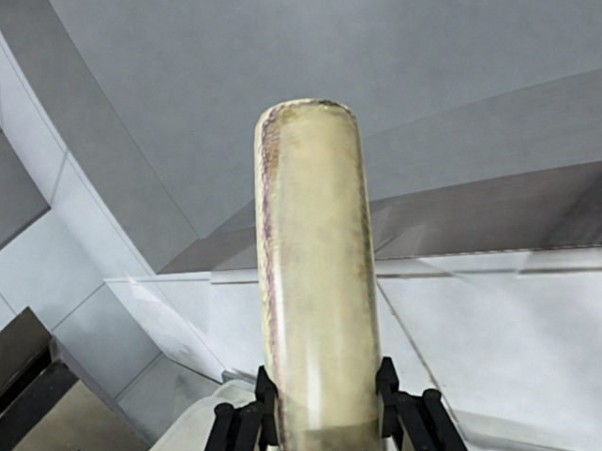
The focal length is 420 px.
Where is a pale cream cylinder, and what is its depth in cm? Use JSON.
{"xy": [308, 364], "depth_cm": 15.1}
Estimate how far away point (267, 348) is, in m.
0.160
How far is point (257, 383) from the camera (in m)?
0.156
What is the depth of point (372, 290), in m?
0.166
